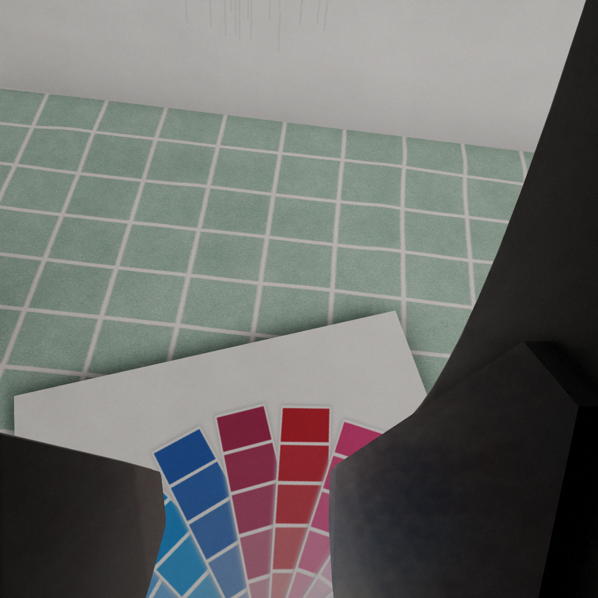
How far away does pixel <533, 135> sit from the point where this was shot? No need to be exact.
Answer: ~48 centimeters
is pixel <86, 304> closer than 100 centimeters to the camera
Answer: yes
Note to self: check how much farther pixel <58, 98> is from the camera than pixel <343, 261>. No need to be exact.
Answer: ~6 centimeters
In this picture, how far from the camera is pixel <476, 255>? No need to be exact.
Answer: ~43 centimeters
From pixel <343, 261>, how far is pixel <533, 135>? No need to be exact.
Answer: ~19 centimeters
